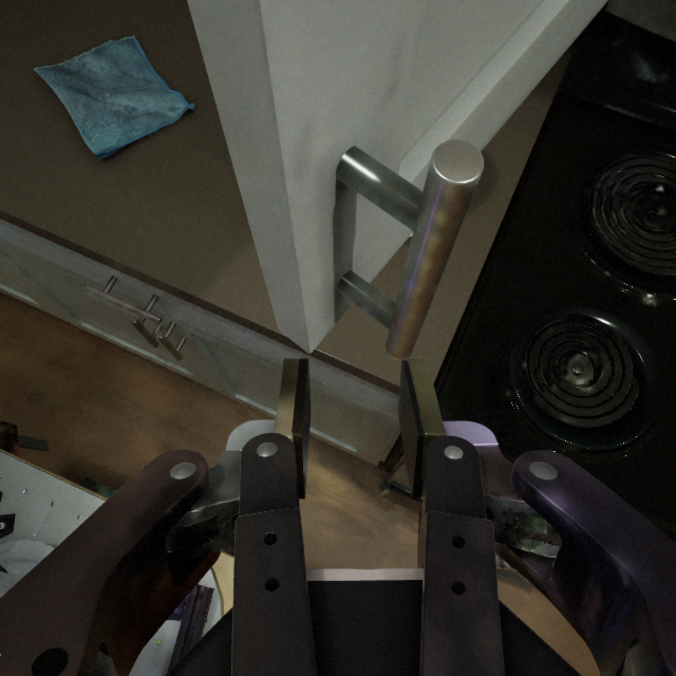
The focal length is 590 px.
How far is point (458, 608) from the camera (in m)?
0.093
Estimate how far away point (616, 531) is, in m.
0.112
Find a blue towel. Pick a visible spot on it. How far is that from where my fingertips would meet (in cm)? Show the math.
Where the fingertips would meet: pixel (355, 384), depth ≈ 17.7 cm
Blue towel: pixel (115, 68), depth ≈ 86.6 cm
Ahead = object depth - fingertip depth = 86.6 - 17.7 = 68.9 cm
Right of the fingertips ≈ -33.4 cm
Down from the fingertips ≈ -41.3 cm
Distance = √(ahead² + right² + down²) = √(68.9² + (-33.4)² + (-41.3)²) = 87.0 cm
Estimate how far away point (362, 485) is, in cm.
156.4
